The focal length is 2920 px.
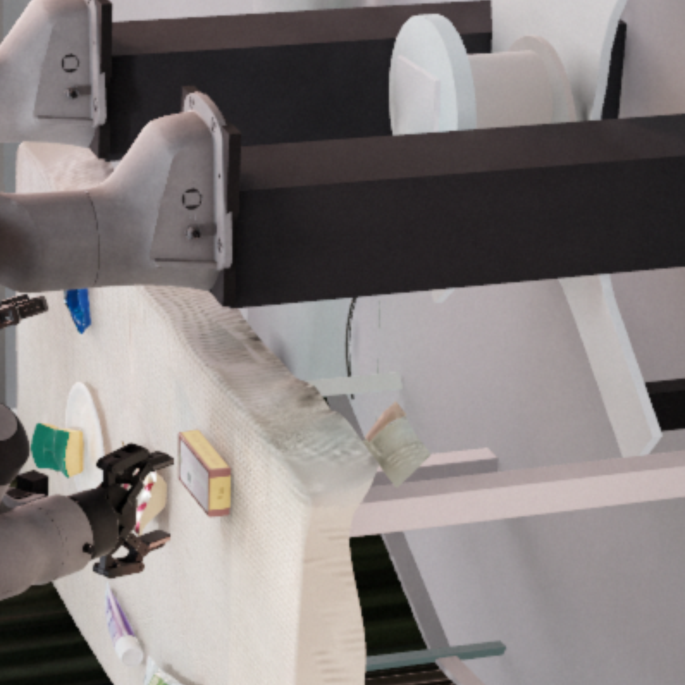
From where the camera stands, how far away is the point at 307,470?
312.5cm

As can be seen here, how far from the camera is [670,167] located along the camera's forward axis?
339.1 cm

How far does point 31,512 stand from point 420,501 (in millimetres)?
427

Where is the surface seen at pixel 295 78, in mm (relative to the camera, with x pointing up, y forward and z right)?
(338, 3735, -61)

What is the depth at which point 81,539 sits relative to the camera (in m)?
3.142

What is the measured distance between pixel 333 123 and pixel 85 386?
47.6 centimetres

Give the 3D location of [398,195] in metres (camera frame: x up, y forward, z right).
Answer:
(0.165, 3.278, 0.063)

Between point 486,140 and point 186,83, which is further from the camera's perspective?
point 186,83

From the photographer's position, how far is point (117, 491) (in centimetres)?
321.8

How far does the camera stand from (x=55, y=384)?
4.013m

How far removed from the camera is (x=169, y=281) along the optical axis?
3248mm

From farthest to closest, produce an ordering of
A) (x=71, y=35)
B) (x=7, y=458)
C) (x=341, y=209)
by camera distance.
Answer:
1. (x=71, y=35)
2. (x=341, y=209)
3. (x=7, y=458)

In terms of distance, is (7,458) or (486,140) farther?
(486,140)

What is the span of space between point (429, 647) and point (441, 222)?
1.301m

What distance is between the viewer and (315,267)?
3.277m

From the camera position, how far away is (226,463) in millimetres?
3316

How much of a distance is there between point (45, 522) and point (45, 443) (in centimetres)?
82.4

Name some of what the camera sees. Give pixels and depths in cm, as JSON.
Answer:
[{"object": "yellow green sponge", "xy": [66, 453], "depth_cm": 388.0}]
